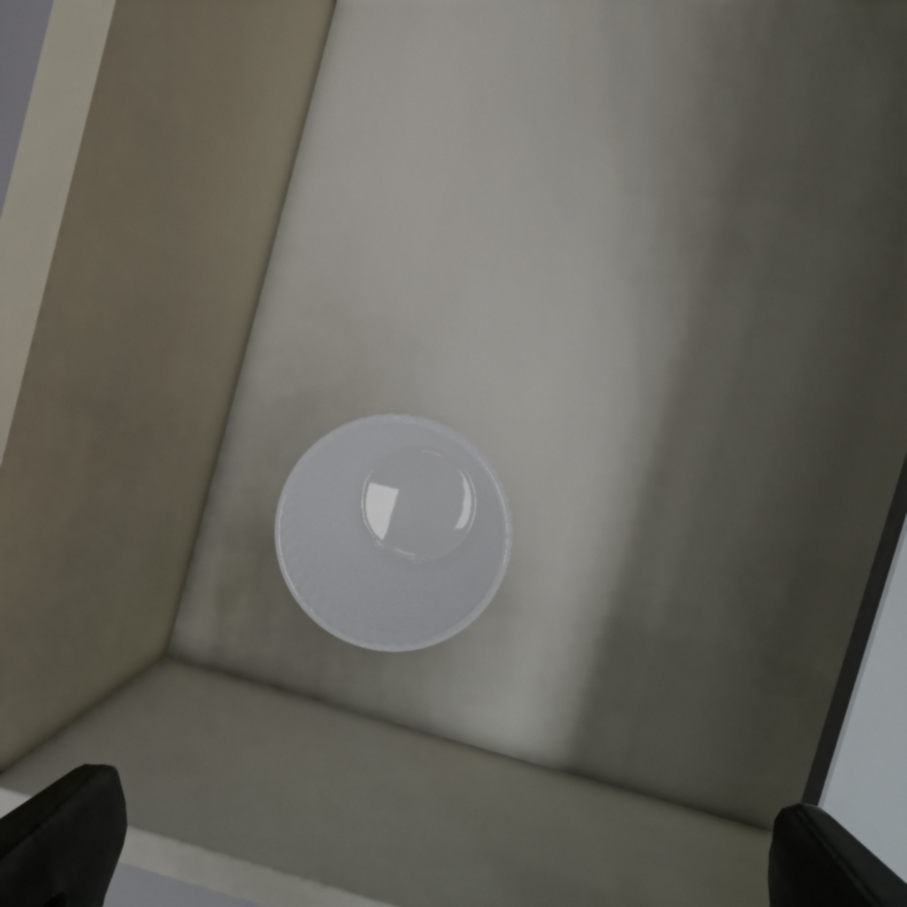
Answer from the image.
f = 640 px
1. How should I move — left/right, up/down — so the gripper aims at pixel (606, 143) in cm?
6.3 centimetres right; 9.6 centimetres up
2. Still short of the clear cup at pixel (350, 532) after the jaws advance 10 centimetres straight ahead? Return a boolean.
True
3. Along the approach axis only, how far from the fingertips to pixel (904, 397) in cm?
22.8 centimetres
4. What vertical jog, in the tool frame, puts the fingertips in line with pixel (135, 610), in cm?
8.7 centimetres down
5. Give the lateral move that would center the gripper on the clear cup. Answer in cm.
5.1 centimetres left
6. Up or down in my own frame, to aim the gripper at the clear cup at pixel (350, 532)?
Down
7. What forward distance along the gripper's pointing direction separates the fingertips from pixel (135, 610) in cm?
15.4 centimetres
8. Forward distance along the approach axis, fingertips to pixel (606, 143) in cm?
27.3 centimetres
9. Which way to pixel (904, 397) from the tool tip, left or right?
Right
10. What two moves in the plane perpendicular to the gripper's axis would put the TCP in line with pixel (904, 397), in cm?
20.3 centimetres right; 1.2 centimetres down
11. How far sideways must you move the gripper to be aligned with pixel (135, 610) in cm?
13.9 centimetres left
